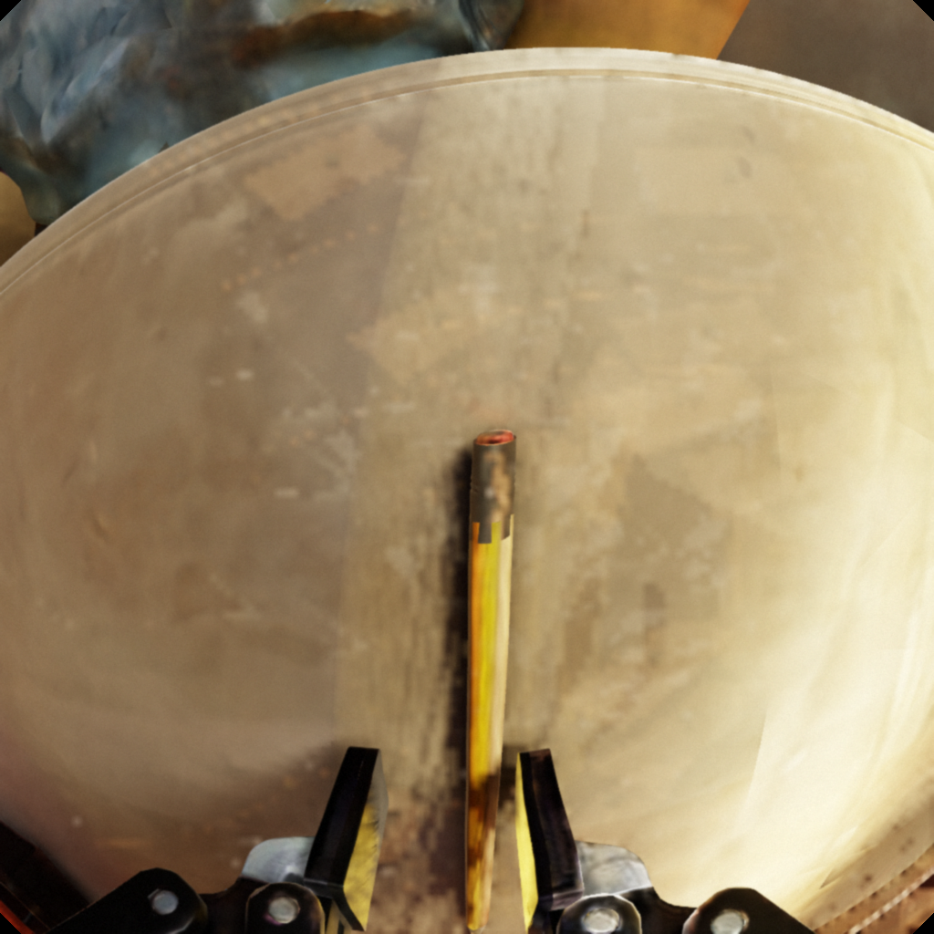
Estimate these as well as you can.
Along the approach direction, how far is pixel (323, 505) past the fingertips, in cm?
Around 0.7 cm

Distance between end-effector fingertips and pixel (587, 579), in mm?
Around 55 mm

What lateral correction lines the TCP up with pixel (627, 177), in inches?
Right: 1.4 in

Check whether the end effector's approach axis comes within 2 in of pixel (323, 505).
No

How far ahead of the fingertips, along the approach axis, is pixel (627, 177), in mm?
Around 8 mm

